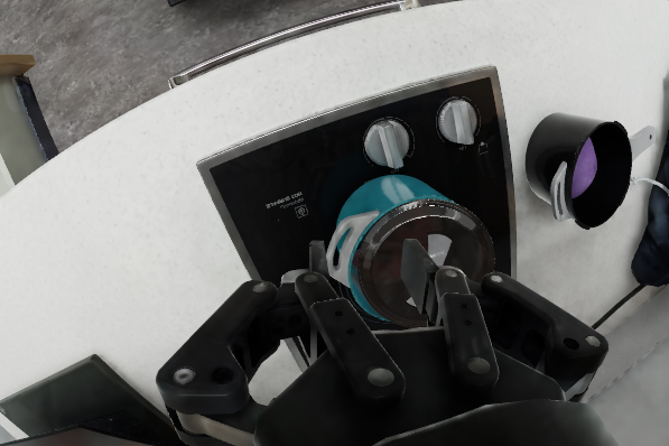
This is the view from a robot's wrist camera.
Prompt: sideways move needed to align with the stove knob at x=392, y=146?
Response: The side offset from the fingertips to the stove knob at x=392, y=146 works out to 45 millimetres to the right.

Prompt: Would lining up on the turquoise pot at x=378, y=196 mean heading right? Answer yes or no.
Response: yes

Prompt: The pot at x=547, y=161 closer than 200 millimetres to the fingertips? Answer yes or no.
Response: no

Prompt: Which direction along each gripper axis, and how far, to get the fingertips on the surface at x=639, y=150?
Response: The displacement from the fingertips to the surface at x=639, y=150 in the end-effector frame is 346 millimetres to the right, 69 millimetres up and 109 millimetres forward.

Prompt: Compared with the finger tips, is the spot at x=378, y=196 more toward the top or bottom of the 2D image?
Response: The spot at x=378, y=196 is nearer the top of the 2D image than the finger tips.

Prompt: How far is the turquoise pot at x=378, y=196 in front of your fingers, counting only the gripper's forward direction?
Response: Ignoring sideways offset, the turquoise pot at x=378, y=196 is ahead of the fingertips along the approach axis by 97 millimetres.

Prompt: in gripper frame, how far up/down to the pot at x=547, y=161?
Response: The up/down offset of the pot at x=547, y=161 from the tool axis, in the end effector's frame, is 37 millimetres up.

